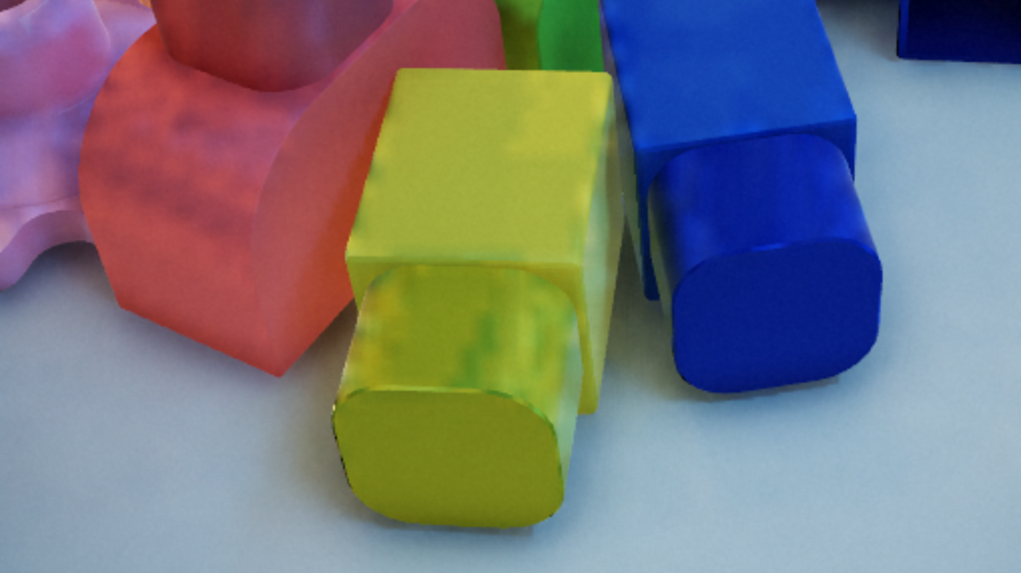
Please compute the straight-line distance between the blue block @ (751, 201) and the yellow block @ (498, 399). Use inches. Digits only. 1.7
How long is the yellow block @ (498, 399) in inches? Digits only. 2.5
